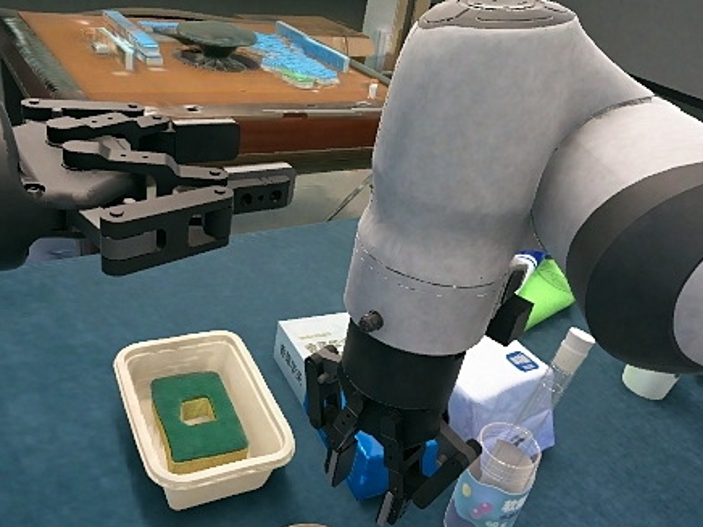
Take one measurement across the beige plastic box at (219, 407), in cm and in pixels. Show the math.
Actual span ~ 12.7 cm
Edges: (133, 436), (268, 391)
Apparent span = sqrt((268 - 133)**2 + (436 - 391)**2) = 142 px
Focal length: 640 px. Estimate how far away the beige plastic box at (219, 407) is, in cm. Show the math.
Depth = focal length * actual span / apparent span = 640 * 12.7 / 142 = 57.2 cm
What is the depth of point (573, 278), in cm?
28.8
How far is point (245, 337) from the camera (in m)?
0.766
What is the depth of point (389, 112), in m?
0.315
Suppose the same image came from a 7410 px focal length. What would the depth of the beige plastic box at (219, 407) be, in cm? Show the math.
Depth = focal length * actual span / apparent span = 7410 * 12.7 / 142 = 662.7 cm
